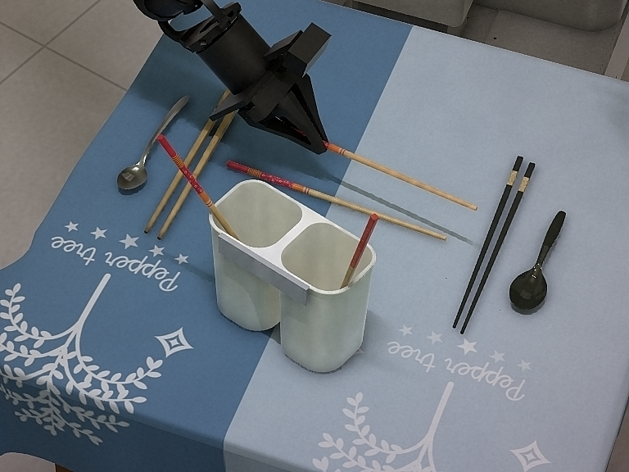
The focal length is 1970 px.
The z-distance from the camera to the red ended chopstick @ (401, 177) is 1.87 m.
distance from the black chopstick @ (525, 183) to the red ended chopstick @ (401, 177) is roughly 0.15 m
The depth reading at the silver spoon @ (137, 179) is 1.94 m.
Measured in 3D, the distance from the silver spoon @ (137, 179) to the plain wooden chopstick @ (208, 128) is 0.10 m.
